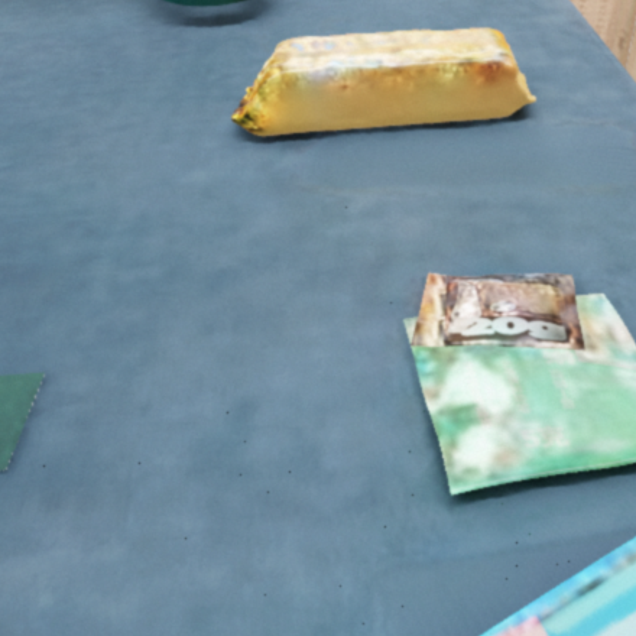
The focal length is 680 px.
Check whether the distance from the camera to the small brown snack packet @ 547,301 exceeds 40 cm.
no
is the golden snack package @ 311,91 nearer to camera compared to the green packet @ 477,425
no
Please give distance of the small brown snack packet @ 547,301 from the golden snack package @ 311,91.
19.7 cm
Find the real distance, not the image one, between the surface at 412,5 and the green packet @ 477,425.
43.7 cm
